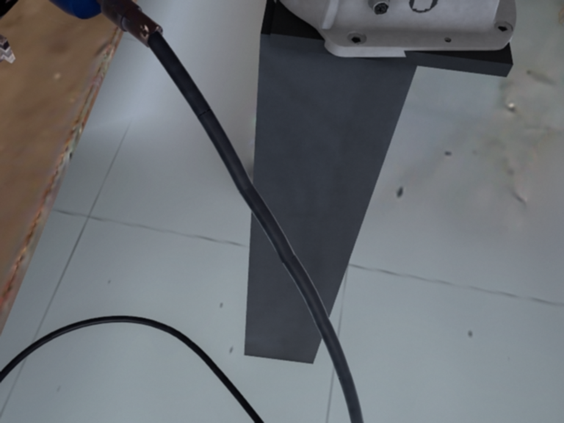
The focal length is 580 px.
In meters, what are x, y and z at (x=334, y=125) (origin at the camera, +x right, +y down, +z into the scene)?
(0.053, -0.087, 0.583)

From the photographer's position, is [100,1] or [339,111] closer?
[100,1]

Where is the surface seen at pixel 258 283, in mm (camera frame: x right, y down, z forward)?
(-36, 110, 891)

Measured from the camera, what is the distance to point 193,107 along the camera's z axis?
470mm

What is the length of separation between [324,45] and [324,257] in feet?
1.250

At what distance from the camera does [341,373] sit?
1.851 feet

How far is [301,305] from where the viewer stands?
94.1cm

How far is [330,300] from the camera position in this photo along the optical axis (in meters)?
0.916

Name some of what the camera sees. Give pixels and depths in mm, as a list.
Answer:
- black hose (319, 319): 533 mm

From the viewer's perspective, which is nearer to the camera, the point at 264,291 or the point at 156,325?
the point at 264,291

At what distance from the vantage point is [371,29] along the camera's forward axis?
484mm

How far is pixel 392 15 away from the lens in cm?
47.7

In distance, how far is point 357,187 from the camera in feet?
2.180

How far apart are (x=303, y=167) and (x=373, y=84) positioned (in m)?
0.144

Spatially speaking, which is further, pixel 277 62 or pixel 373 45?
pixel 277 62

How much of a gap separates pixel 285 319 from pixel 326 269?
0.203m

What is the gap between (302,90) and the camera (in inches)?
21.58

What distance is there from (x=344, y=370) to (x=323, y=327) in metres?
0.059
